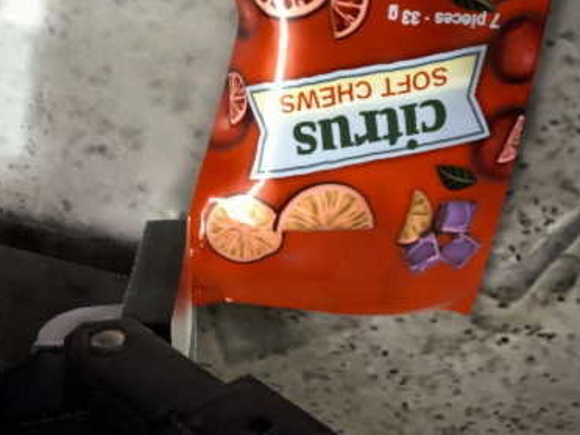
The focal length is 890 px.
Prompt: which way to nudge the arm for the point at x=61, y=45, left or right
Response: Left for the point at x=61, y=45.

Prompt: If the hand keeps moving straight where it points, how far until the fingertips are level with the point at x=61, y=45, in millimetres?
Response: 124 millimetres forward.

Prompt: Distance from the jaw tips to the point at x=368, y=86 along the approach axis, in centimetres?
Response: 9.7 centimetres ahead.

